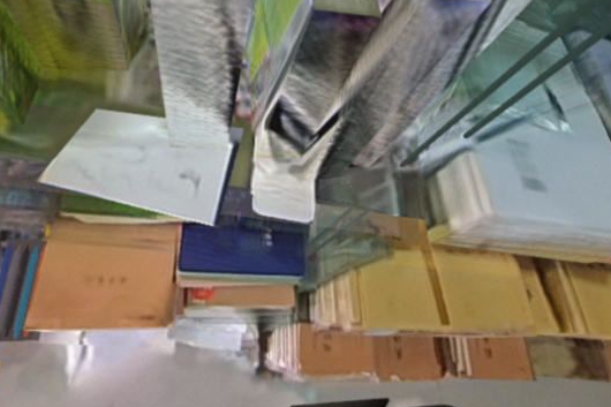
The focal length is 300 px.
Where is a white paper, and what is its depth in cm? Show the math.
Pixel: (74, 166)
Opposite edges: (59, 153), (225, 195)
Span in the image = √((225 − 59)² + (195 − 153)²) = 171 px
Physical span ≈ 12.0 cm
Depth = focal length × physical span ÷ span in the image = 300 × 12.0 ÷ 171 = 21.1 cm
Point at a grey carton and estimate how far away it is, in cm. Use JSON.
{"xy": [194, 19], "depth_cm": 13.8}
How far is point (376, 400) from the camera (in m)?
0.751
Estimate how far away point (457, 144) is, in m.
0.250
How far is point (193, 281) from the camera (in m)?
0.486
